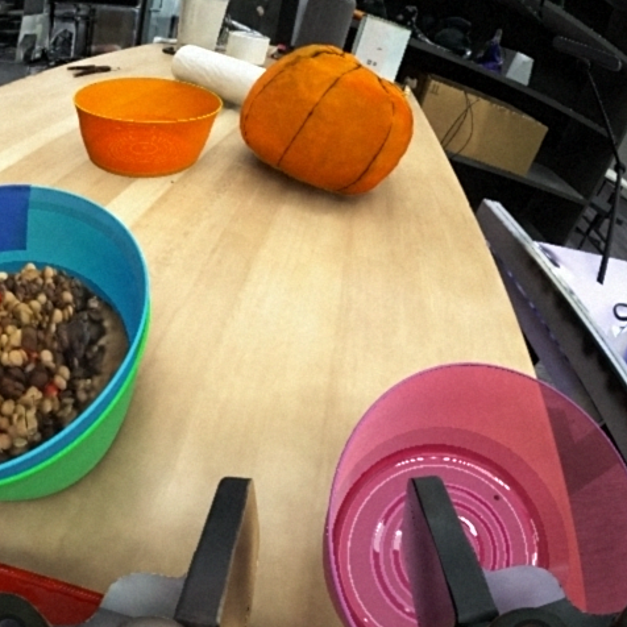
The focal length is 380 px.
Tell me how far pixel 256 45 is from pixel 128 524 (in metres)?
0.71

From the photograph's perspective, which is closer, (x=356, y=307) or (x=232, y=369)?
(x=232, y=369)

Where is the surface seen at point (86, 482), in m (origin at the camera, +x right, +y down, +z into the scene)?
(-0.078, 0.063, 0.110)

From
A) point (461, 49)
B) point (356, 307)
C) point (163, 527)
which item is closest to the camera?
point (163, 527)

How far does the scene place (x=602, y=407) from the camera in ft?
0.94

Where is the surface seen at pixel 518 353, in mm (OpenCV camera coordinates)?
(127, 30, 217)

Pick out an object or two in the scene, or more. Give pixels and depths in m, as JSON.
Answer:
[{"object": "orange ball", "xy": [289, 129], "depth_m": 0.241}, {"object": "orange bowl", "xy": [127, 142], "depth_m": 0.214}, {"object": "green bowl", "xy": [103, 430], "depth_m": 0.093}]

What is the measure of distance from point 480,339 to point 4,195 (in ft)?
0.85

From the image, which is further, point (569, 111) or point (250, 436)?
point (569, 111)

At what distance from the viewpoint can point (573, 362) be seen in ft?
1.07

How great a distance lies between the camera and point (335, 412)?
16.2 cm

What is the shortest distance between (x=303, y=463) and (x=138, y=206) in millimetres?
184

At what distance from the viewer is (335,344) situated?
0.620ft

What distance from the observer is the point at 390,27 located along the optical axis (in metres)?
0.68

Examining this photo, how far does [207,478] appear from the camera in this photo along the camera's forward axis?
12.7 centimetres

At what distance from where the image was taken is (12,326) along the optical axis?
0.11 metres

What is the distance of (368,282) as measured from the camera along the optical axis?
0.755ft

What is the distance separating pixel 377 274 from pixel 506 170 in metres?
1.58
